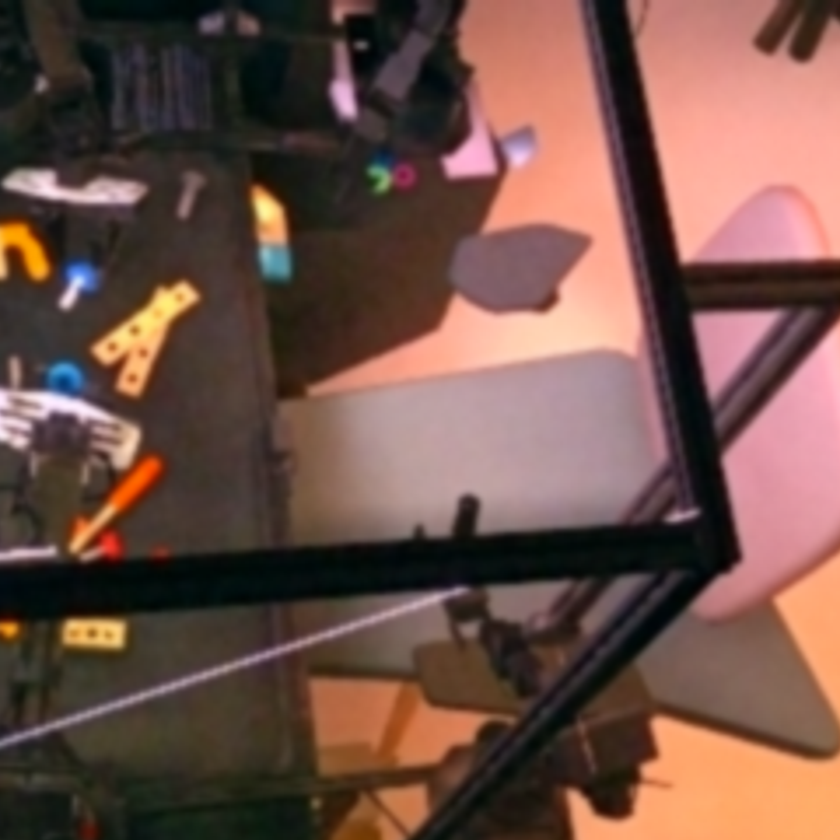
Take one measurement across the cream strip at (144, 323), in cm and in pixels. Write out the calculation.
Real size: about 14.9 cm
Opposite edges: (98, 357), (192, 289)
Size in pixels = sqrt((192 - 98)^2 + (357 - 289)^2) = 116 px
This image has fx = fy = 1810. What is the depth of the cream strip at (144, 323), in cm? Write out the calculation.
Depth = focal length * real size / size in pixels = 1810 * 14.9 / 116 = 232.5 cm
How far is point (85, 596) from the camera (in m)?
0.784
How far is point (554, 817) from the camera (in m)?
2.052
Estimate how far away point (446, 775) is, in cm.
210.0
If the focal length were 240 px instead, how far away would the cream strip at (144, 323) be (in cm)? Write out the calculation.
Depth = focal length * real size / size in pixels = 240 * 14.9 / 116 = 30.8 cm
